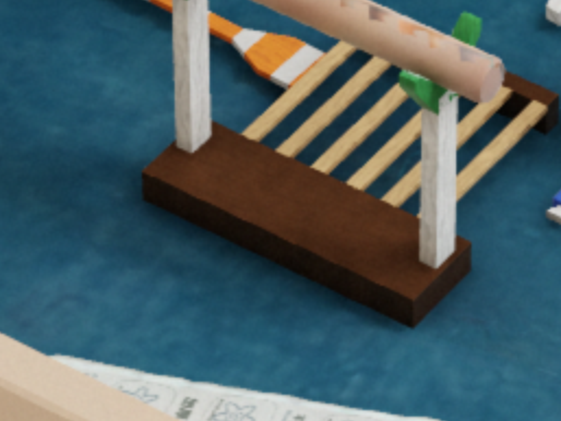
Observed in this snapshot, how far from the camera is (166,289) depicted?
3.275 meters

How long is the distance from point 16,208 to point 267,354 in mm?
201

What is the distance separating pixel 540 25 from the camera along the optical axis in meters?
3.451

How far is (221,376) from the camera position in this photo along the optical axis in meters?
3.220

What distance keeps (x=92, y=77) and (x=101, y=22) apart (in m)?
0.053

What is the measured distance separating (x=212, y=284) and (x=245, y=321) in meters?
0.038

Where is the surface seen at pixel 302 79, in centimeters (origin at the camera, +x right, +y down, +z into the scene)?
(1.4, -8.1, 337.8)

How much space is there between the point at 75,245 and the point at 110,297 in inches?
2.02

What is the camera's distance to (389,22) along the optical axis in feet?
10.353

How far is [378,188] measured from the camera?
334.0cm

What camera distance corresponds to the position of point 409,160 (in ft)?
11.018

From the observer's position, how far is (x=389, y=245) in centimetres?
326.6

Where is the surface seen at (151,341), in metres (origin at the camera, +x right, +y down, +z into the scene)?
(-0.076, 0.078, 3.242)

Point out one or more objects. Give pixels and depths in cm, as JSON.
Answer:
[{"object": "brown slatted rack", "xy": [420, 267], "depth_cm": 325.2}]

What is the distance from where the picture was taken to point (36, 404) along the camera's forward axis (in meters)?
1.819
